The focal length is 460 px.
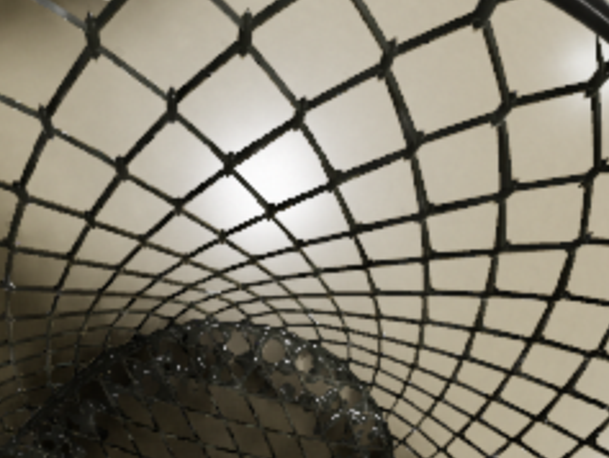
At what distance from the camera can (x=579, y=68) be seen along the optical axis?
7.45 inches

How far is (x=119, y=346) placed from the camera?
0.369 feet

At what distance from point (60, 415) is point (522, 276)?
15.8 cm

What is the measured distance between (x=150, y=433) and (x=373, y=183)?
100 millimetres

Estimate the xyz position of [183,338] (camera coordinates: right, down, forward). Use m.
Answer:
(-0.033, 0.030, 0.120)

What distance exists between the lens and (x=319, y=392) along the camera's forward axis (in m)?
0.127

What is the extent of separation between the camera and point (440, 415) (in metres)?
0.136

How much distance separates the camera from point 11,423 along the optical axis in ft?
0.333

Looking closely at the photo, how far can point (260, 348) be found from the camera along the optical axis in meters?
0.123

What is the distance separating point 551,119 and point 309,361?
142 mm

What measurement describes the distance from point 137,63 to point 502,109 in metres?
0.123

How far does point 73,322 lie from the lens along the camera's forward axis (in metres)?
0.113

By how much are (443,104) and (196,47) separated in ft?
0.291

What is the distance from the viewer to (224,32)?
0.143 meters

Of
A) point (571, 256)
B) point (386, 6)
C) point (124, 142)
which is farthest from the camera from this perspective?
point (386, 6)

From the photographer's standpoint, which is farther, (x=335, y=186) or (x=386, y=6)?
(x=386, y=6)

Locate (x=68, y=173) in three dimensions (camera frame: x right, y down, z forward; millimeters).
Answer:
(-69, -17, 120)

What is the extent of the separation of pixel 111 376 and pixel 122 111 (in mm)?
79

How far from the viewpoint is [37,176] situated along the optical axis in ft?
0.385

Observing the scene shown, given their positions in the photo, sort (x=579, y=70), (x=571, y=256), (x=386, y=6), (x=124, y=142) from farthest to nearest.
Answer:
(x=579, y=70)
(x=386, y=6)
(x=124, y=142)
(x=571, y=256)

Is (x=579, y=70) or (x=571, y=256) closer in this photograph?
(x=571, y=256)

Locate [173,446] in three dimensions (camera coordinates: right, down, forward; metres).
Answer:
(-0.034, 0.061, 0.113)
